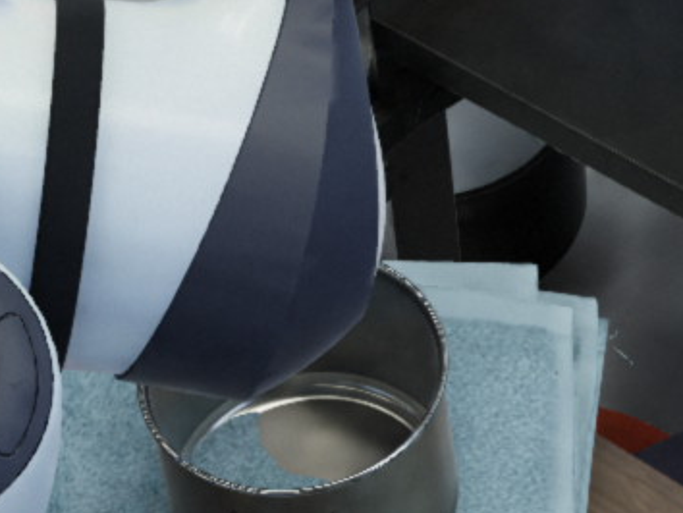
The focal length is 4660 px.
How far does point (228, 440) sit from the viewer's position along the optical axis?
1.477m

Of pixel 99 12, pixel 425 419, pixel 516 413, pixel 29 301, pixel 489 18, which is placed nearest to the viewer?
pixel 29 301

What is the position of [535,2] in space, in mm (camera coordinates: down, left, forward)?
(-86, -66, 1584)

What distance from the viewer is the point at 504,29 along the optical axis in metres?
1.577

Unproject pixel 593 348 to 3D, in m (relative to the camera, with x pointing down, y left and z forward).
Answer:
(0.030, -0.082, 1.516)

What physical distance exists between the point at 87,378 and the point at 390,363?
10.1cm

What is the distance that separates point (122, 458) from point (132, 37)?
0.333 metres

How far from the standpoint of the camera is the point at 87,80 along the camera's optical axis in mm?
1147

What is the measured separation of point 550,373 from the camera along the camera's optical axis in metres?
1.496

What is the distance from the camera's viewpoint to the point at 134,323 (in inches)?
45.74

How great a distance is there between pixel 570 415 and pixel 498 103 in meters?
0.132

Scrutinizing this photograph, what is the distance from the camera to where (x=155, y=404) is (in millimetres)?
1429

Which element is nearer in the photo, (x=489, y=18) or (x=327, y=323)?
(x=327, y=323)

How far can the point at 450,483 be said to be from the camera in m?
1.437

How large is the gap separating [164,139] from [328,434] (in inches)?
13.37

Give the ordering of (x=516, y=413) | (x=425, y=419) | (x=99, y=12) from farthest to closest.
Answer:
(x=516, y=413) > (x=425, y=419) > (x=99, y=12)

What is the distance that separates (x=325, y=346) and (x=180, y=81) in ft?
0.266

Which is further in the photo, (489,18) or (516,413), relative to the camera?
(489,18)

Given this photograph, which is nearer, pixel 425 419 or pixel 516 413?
pixel 425 419

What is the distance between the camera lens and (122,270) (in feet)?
3.779

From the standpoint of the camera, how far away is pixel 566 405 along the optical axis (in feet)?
4.881

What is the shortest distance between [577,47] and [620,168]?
0.052 meters

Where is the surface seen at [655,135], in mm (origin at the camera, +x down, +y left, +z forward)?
(-40, -104, 1541)
